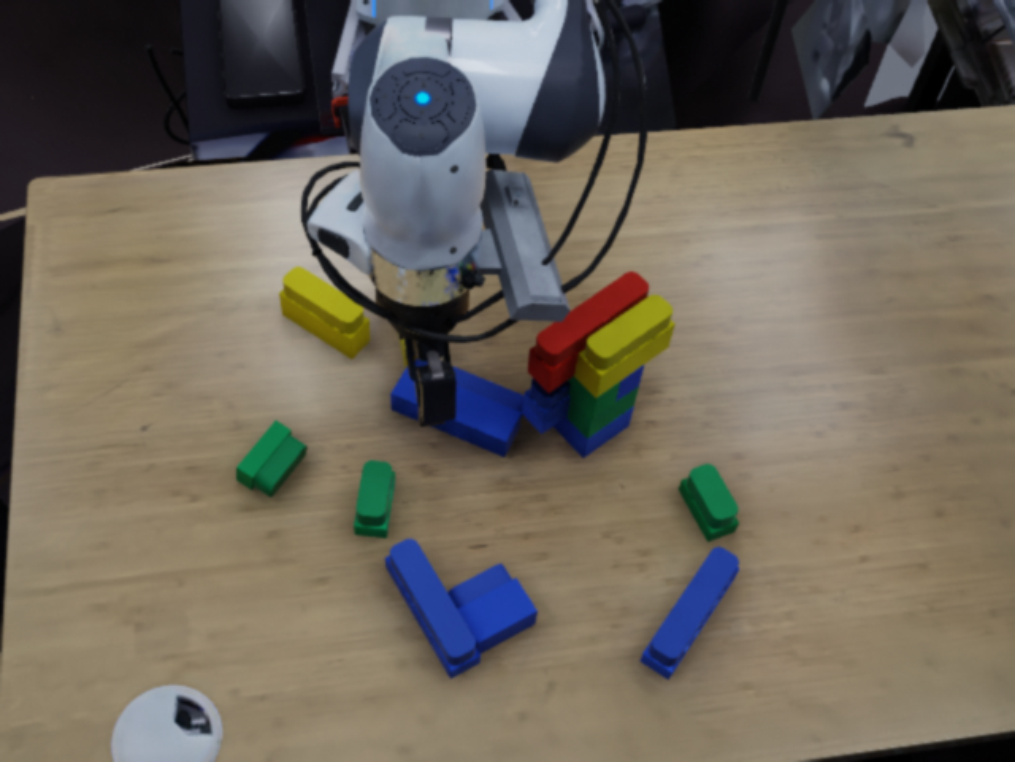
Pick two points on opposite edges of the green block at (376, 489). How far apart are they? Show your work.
Real size ≈ 7.1 cm
Endpoints: (369, 536), (381, 461)
Size in pixels = √((381 - 369)² + (536 - 461)²) = 76 px
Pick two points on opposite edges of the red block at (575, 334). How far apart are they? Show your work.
Real size ≈ 13.8 cm
Endpoints: (533, 377), (637, 273)
Size in pixels = √((637 - 533)² + (377 - 273)²) = 147 px
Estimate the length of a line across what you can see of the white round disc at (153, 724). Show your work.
Real size ≈ 8.7 cm
Endpoints: (117, 724), (218, 724)
Size in pixels = 218 - 117 = 101 px
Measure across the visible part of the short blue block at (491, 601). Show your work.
Real size ≈ 6.4 cm
Endpoints: (477, 574), (510, 636)
Size in pixels = √((510 - 477)² + (636 - 574)²) = 70 px
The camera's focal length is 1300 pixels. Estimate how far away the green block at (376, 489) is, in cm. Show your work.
Depth = focal length × real size / size in pixels = 1300 × 7.1 / 76 = 121.4 cm
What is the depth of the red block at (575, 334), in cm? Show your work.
Depth = focal length × real size / size in pixels = 1300 × 13.8 / 147 = 122.0 cm
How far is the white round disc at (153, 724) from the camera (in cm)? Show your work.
Depth = focal length × real size / size in pixels = 1300 × 8.7 / 101 = 112.0 cm
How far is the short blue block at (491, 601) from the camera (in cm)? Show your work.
Depth = focal length × real size / size in pixels = 1300 × 6.4 / 70 = 118.9 cm
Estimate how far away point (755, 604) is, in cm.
123.0
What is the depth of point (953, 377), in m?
1.387
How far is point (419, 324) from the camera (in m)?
1.006
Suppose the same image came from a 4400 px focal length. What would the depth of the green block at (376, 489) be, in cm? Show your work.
Depth = focal length × real size / size in pixels = 4400 × 7.1 / 76 = 411.1 cm
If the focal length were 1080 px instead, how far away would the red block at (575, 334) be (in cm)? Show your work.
Depth = focal length × real size / size in pixels = 1080 × 13.8 / 147 = 101.4 cm
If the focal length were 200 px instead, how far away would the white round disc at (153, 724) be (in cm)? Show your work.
Depth = focal length × real size / size in pixels = 200 × 8.7 / 101 = 17.2 cm
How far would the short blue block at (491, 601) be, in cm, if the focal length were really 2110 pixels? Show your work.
Depth = focal length × real size / size in pixels = 2110 × 6.4 / 70 = 192.9 cm
